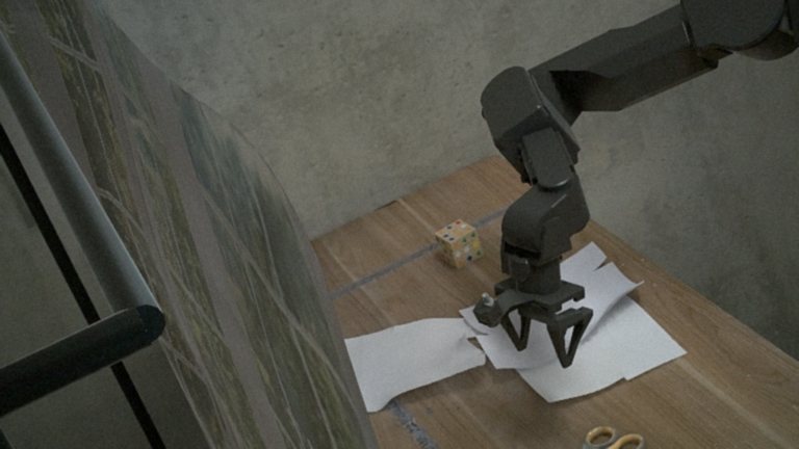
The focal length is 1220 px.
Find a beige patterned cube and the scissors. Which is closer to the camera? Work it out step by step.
Beige patterned cube: pixel (460, 238), depth ≈ 207.3 cm
Scissors: pixel (613, 432), depth ≈ 160.9 cm
Comparison: 160.9 < 207.3
Closer to the camera: scissors
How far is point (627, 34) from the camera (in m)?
1.634
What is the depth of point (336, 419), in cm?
67.1
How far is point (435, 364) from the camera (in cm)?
186.9
